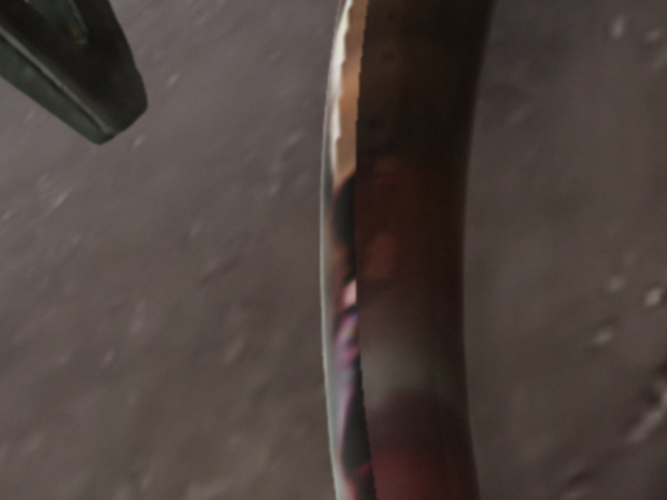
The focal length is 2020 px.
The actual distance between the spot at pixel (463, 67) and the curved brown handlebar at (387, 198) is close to 0.037 m.
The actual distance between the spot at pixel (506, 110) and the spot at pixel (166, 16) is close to 0.151 m.
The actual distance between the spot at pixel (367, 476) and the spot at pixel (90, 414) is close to 0.144 m.
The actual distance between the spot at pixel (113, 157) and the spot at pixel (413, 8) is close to 0.150 m.
